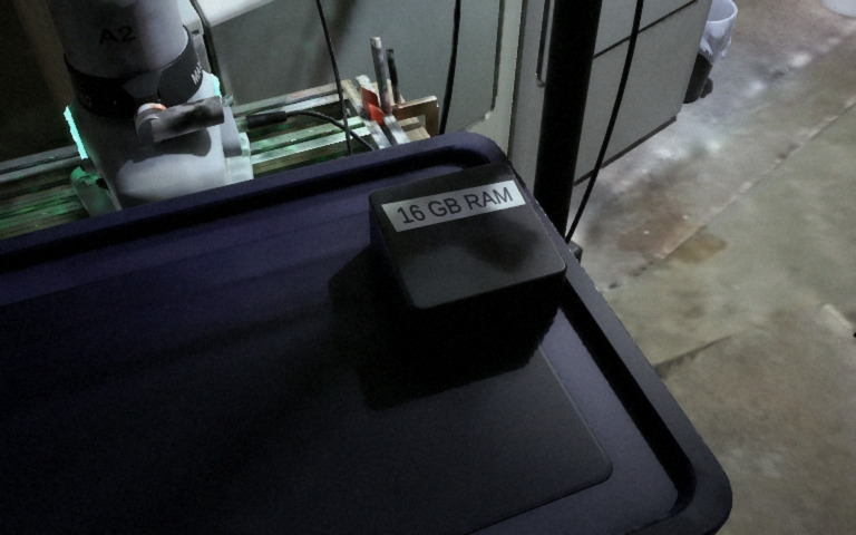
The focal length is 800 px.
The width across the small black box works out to 12.0 cm.
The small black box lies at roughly 54.1 cm from the camera.
